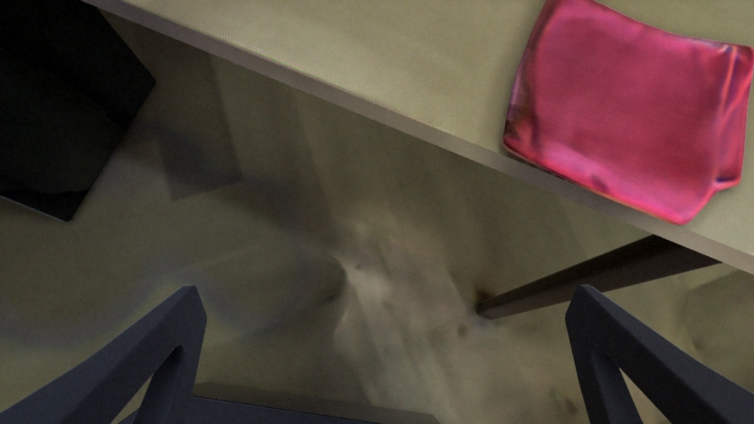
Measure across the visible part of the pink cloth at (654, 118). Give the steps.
True size: about 16.5 cm
Endpoints: (515, 77), (745, 145)
Apparent size = sqrt((745 - 515)^2 + (145 - 77)^2) = 240 px
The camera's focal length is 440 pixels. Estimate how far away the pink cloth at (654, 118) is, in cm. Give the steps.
Distance = focal length * true size / apparent size = 440 * 16.5 / 240 = 30.2 cm
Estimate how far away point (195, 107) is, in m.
1.170
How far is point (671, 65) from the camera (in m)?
0.324
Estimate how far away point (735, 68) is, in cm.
31.4
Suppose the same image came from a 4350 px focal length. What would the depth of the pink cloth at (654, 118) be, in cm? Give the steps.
Distance = focal length * true size / apparent size = 4350 * 16.5 / 240 = 299.1 cm
